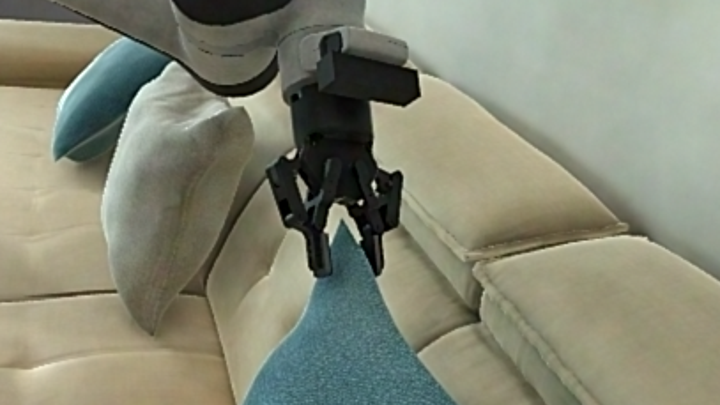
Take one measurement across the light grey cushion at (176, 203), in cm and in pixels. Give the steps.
Real size ≈ 21.5 cm
Opposite edges: (108, 176), (224, 223)
Size in the image = √((224 − 108)² + (223 − 176)²) = 125 px
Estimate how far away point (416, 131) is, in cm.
98.6
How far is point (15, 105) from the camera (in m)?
1.969
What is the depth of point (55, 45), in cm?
217.0
